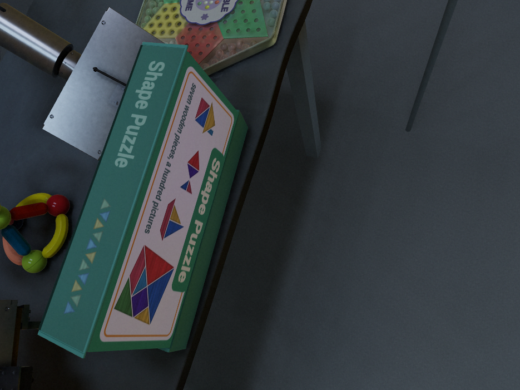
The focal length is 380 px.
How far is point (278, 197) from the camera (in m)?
1.270
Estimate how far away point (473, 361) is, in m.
0.977
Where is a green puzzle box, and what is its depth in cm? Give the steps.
Pixel: (159, 197)
Opposite edges: (107, 351), (207, 74)
Span in pixels = √((207 - 107)² + (351 - 74)²) = 294 px
Real span ≈ 29.6 cm
Depth = focal length × real span / span in pixels = 380 × 29.6 / 294 = 38.3 cm
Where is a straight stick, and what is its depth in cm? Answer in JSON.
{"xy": [16, 245], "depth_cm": 53.4}
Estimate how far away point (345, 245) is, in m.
1.159
